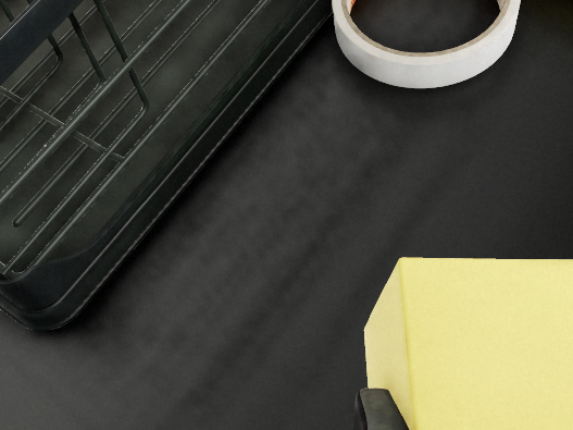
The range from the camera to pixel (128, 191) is 32 cm.
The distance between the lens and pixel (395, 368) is 11 cm.
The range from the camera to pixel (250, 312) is 30 cm.
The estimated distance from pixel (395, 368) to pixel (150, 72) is 27 cm.
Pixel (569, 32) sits 34 cm from the camera.
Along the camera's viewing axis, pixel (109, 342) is 30 cm out.
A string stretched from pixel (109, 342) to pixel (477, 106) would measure 20 cm.
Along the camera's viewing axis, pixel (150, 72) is 35 cm out.
